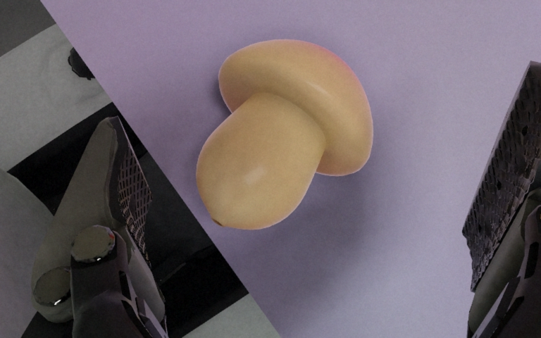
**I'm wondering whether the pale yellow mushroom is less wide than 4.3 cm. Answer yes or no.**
No

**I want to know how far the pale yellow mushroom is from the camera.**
About 16.8 cm

